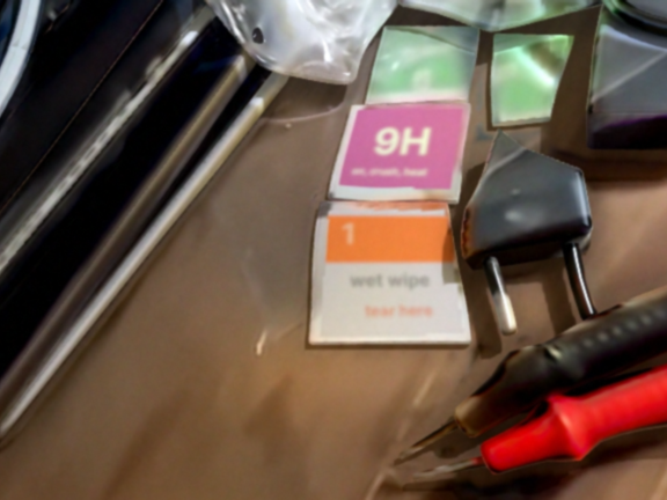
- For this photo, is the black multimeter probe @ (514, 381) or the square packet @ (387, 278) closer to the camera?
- The black multimeter probe.
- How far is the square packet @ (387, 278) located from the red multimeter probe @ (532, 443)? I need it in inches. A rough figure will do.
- 2 inches.
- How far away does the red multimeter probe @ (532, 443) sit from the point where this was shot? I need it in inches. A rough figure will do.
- 5 inches.
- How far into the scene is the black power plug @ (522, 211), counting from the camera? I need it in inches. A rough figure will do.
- 5 inches.
